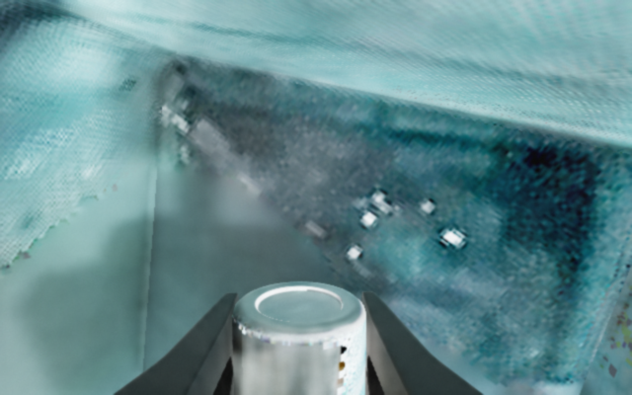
By my estimate, the surface at [41, 41] is 11.9 centimetres from the camera.
The nearer to the camera, of the surface at [421, 143] and the surface at [223, 313], is the surface at [223, 313].
Taking depth into account, the surface at [46, 261] and the surface at [126, 16] are 7.7 centimetres apart.
